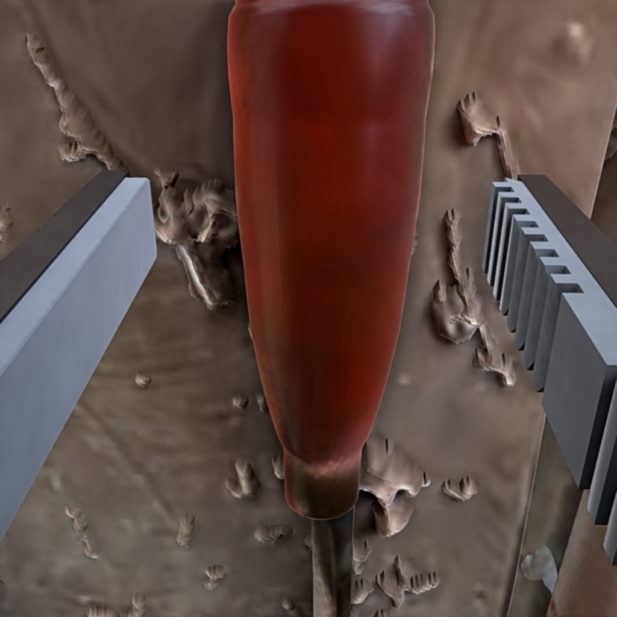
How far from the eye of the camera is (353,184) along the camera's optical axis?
10.6 cm

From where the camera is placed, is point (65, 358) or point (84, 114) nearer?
point (65, 358)

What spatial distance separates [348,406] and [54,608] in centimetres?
8.8

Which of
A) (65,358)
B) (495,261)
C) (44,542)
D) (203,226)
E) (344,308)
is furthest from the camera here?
(44,542)

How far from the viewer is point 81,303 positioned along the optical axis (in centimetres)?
7.0

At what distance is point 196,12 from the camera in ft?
0.42

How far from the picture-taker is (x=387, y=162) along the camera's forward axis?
107 millimetres

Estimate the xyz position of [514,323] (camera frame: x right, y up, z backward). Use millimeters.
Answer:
(23, -2, -81)

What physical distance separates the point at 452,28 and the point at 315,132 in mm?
43

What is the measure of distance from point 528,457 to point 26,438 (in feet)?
0.38

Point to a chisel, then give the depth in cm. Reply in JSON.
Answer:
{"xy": [335, 111], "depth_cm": 10.2}

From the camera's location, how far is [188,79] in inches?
5.14

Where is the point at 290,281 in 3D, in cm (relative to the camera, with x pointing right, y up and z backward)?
(-0.3, 0.4, -11.3)

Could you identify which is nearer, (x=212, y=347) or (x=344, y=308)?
(x=344, y=308)

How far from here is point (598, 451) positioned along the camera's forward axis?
5.7 centimetres

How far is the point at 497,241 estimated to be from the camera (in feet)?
0.29

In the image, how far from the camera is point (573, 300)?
0.205 feet
